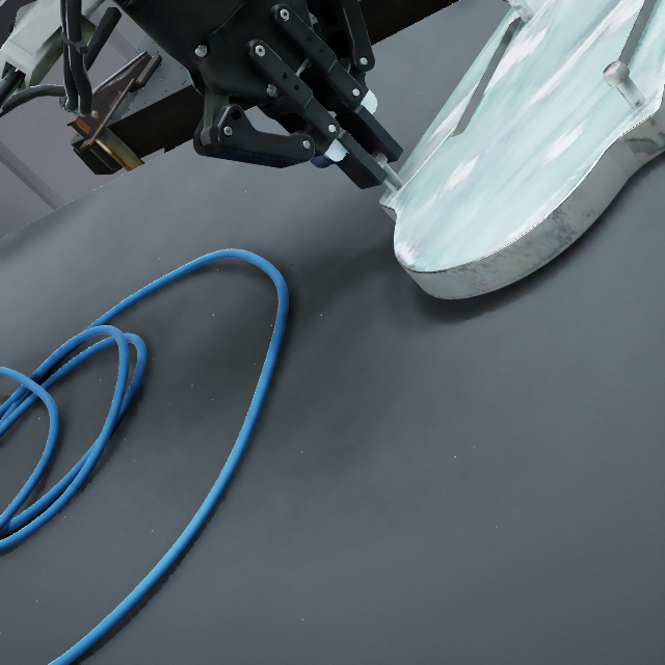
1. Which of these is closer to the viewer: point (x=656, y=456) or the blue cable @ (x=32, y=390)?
point (x=656, y=456)
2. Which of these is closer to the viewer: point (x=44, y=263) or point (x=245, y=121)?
point (x=245, y=121)
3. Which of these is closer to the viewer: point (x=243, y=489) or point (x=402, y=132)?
point (x=243, y=489)
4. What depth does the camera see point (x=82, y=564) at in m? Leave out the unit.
0.913
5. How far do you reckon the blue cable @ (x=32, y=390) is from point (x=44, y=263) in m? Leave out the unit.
0.275
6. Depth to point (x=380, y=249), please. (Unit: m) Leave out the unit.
0.918
